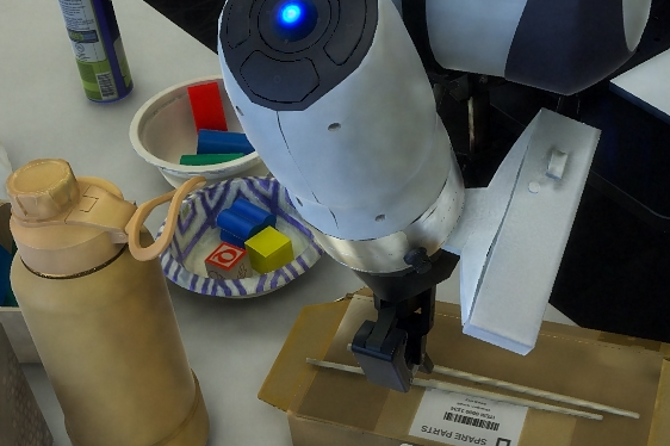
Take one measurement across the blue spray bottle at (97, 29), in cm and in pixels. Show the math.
Real size: about 5.0 cm
Endpoints: (69, 38), (117, 24)
Size in the image = sqrt((117 - 69)^2 + (38 - 24)^2) = 50 px
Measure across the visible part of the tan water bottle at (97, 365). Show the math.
Real size: about 8.7 cm
Endpoints: (50, 381), (182, 339)
Size in the image = sqrt((182 - 50)^2 + (381 - 339)^2) = 139 px
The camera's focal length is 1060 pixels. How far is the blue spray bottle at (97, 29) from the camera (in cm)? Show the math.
Distance = focal length * real size / size in the image = 1060 * 5.0 / 50 = 106.0 cm
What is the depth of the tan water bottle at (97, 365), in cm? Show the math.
Distance = focal length * real size / size in the image = 1060 * 8.7 / 139 = 66.3 cm
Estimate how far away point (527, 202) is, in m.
0.572
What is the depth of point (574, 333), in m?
0.818
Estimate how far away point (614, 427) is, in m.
0.738
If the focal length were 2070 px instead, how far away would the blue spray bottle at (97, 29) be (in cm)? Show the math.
Distance = focal length * real size / size in the image = 2070 * 5.0 / 50 = 207.0 cm
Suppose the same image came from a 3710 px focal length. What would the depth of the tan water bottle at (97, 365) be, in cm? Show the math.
Distance = focal length * real size / size in the image = 3710 * 8.7 / 139 = 232.2 cm
